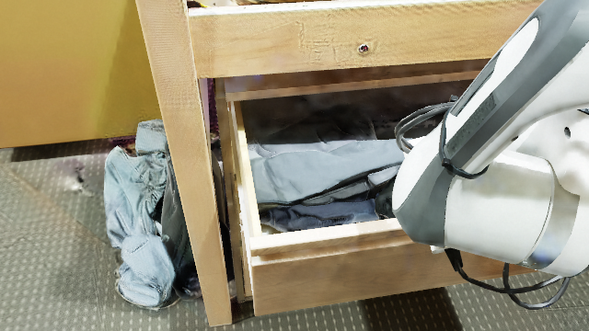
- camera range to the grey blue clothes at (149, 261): 134.9 cm
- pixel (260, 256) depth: 66.5 cm
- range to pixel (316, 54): 72.8 cm
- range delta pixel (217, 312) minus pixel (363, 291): 48.6 cm
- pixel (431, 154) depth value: 38.1 cm
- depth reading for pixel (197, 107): 75.6 cm
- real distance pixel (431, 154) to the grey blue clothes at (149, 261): 113.4 cm
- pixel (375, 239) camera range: 67.4 cm
